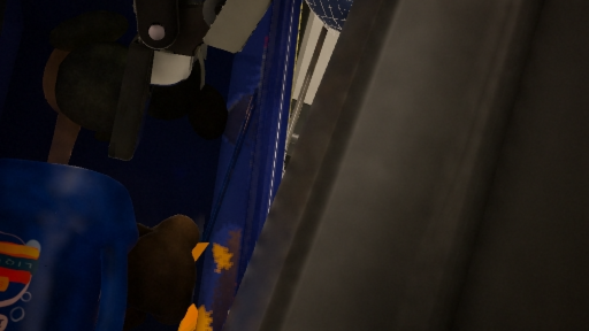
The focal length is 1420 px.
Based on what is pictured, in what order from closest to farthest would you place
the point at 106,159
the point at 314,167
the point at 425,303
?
the point at 425,303
the point at 314,167
the point at 106,159

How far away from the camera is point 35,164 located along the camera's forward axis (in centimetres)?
54.1

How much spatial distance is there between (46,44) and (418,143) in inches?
15.10

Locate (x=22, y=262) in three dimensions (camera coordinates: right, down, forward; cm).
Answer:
(-10.0, 3.6, 52.4)

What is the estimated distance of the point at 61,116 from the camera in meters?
0.625

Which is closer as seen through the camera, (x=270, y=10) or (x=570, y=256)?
(x=570, y=256)

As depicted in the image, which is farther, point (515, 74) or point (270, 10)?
point (270, 10)

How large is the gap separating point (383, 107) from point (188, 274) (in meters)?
0.276

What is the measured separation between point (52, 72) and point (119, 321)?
0.509 feet

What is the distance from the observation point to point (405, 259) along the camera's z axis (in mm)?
282

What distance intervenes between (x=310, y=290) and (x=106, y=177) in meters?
0.276

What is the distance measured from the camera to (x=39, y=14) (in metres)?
0.648

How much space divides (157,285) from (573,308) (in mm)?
294

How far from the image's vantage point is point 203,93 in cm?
62.5

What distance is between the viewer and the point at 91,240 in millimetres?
528

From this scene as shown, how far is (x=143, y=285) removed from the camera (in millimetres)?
561

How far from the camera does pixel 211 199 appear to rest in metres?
0.621

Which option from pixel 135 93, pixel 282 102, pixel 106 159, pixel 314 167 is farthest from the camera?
pixel 106 159

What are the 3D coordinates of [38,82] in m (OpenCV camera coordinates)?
(-0.115, -0.038, 0.641)

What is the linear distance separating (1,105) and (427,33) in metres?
0.346

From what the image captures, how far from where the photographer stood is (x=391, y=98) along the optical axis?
0.304m

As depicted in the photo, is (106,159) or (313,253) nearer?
(313,253)

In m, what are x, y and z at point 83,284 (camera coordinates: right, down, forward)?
(-0.079, 0.045, 0.532)
